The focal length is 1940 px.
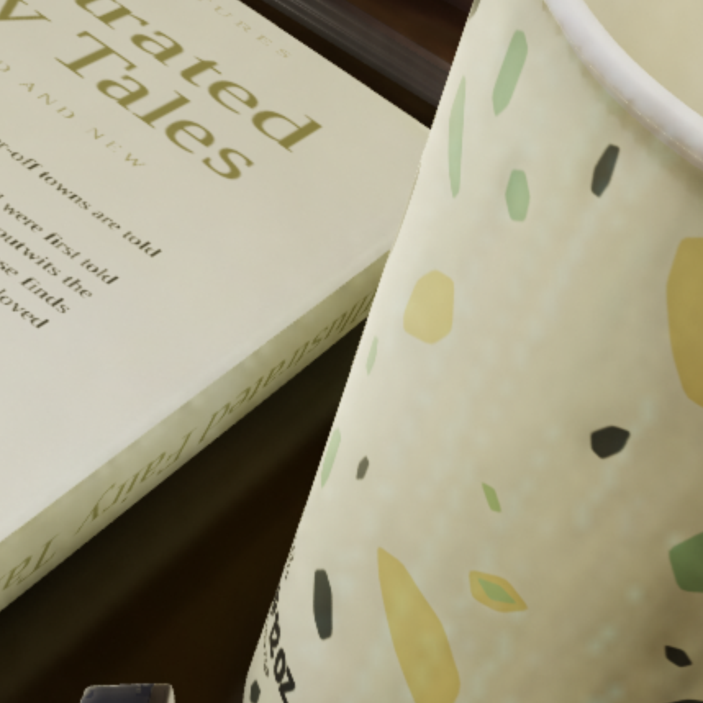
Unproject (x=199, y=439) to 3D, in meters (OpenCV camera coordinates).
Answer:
(-0.021, 0.012, 0.267)

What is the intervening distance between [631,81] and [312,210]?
145 mm

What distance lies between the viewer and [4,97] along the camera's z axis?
287mm

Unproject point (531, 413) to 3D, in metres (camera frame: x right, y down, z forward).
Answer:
(0.016, 0.006, 0.176)

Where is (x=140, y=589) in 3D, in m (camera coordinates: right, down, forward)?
(-0.027, 0.031, 0.250)

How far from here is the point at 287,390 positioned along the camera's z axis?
0.293 metres

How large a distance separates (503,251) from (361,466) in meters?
0.037

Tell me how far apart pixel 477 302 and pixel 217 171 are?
121 mm

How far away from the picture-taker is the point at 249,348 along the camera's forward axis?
0.866 feet

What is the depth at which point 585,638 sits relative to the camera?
0.184 metres

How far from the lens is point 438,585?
193 millimetres

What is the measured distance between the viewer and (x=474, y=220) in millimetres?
179

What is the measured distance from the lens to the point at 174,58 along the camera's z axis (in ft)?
1.030

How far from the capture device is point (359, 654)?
20.7cm

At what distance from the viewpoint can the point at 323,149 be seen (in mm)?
311

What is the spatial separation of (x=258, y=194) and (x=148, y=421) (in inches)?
2.38
